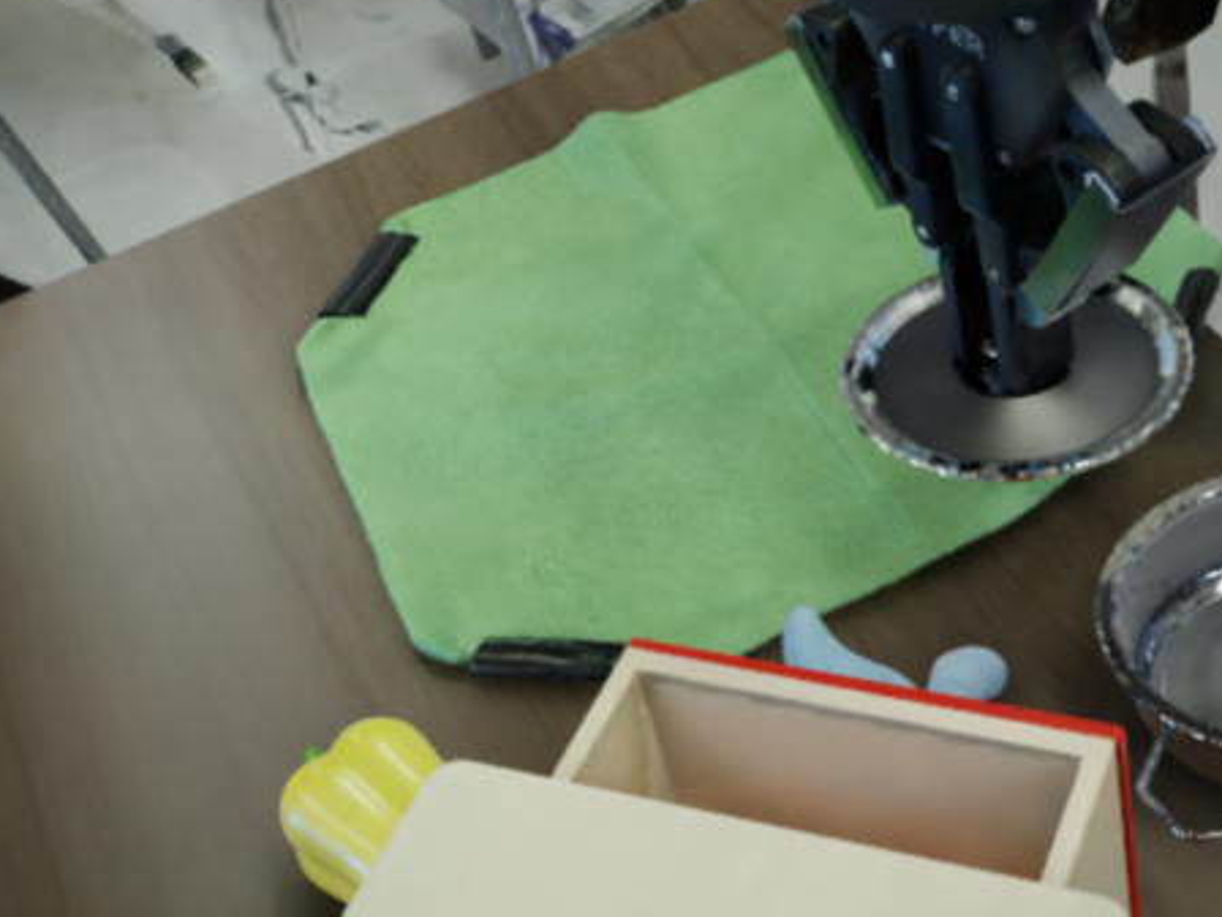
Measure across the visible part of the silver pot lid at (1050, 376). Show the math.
Actual size ≈ 9.7 cm
Endpoints: (841, 376), (1191, 376)
Size in the image = 1191 - 841 = 350 px
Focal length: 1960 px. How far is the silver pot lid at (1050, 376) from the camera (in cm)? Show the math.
Depth = focal length · actual size / size in the image = 1960 · 9.7 / 350 = 54.3 cm
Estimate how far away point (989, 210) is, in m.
0.49
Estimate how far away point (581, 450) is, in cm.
65.0
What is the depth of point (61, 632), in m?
0.65
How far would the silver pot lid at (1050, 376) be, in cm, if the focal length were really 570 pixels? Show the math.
Depth = focal length · actual size / size in the image = 570 · 9.7 / 350 = 15.8 cm
